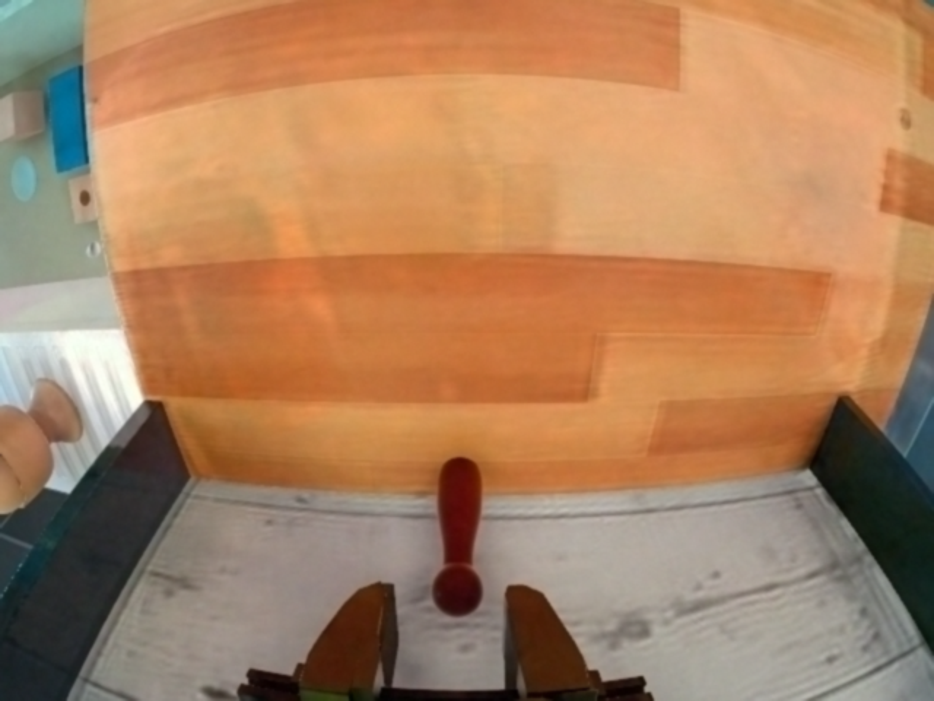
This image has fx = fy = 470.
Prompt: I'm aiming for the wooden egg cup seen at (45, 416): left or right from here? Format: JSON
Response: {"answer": "left"}

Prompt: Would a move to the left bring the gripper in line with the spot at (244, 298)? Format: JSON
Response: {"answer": true}

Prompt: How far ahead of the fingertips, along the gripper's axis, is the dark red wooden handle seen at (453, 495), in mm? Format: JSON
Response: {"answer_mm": 43}

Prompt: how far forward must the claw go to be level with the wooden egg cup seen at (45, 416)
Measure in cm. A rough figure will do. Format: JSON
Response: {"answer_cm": 5}

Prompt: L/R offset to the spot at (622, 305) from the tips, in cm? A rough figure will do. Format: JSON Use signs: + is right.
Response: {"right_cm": 6}

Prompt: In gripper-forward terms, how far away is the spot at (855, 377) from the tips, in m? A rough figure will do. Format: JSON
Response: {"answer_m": 0.05}

